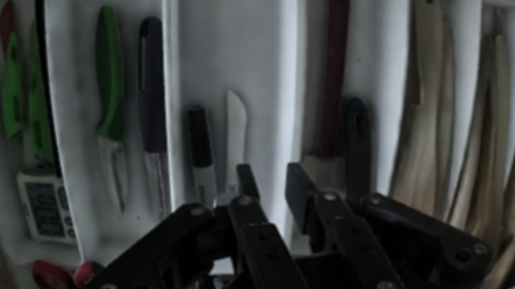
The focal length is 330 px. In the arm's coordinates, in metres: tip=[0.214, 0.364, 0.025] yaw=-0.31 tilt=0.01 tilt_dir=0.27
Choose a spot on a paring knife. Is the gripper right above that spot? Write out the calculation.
Paring knife: pixel (235, 143)
Going straight down, the gripper lands at: (241, 123)
Error right in the picture ~ -0.005 m
Error up in the picture ~ -0.018 m
Picture right, in the arm's axes = (cos(yaw), sin(yaw)) = (cos(-0.31), sin(-0.31)) = (0.952, -0.305)
Picture up, in the arm's axes = (-sin(yaw), cos(yaw)) = (0.305, 0.952)
Move = error right * picture right + error up * picture up = -0.005 * (0.952, -0.305) + (-0.018) * (0.305, 0.952) = (-0.010, -0.016) m
Target = tip + move = (0.214, 0.364) + (-0.010, -0.016) = (0.204, 0.348) m
Distance to move = sqrt((-0.010)**2 + (-0.016)**2) = 0.019 m
Lined up (within 0.02 m)? 0.019 < 0.02, so yes
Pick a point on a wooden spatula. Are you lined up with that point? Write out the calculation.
Wooden spatula: pixel (417, 195)
Going straight down, the gripper lands at: (241, 123)
Error right in the picture ~ 0.172 m
Error up in the picture ~ -0.066 m
Picture right, in the arm's axes = (cos(yaw), sin(yaw)) = (cos(-0.31), sin(-0.31)) = (0.952, -0.305)
Picture up, in the arm's axes = (-sin(yaw), cos(yaw)) = (0.305, 0.952)
Move = error right * picture right + error up * picture up = 0.172 * (0.952, -0.305) + (-0.066) * (0.305, 0.952) = (0.144, -0.115) m
Target = tip + move = (0.214, 0.364) + (0.144, -0.115) = (0.358, 0.249) m
Distance to move = sqrt(0.144**2 + (-0.115)**2) = 0.184 m
Lined up (within 0.02 m)? 0.184 >= 0.02, so no
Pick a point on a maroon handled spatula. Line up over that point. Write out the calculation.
Maroon handled spatula: pixel (321, 173)
Going straight down, the gripper lands at: (241, 123)
Error right in the picture ~ 0.075 m
Error up in the picture ~ -0.048 m
Picture right, in the arm's axes = (cos(yaw), sin(yaw)) = (cos(-0.31), sin(-0.31)) = (0.952, -0.305)
Picture up, in the arm's axes = (-sin(yaw), cos(yaw)) = (0.305, 0.952)
Move = error right * picture right + error up * picture up = 0.075 * (0.952, -0.305) + (-0.048) * (0.305, 0.952) = (0.057, -0.069) m
Target = tip + move = (0.214, 0.364) + (0.057, -0.069) = (0.271, 0.295) m
Distance to move = sqrt(0.057**2 + (-0.069)**2) = 0.089 m
Lined up already (within 0.02 m)? 0.089 >= 0.02, so no
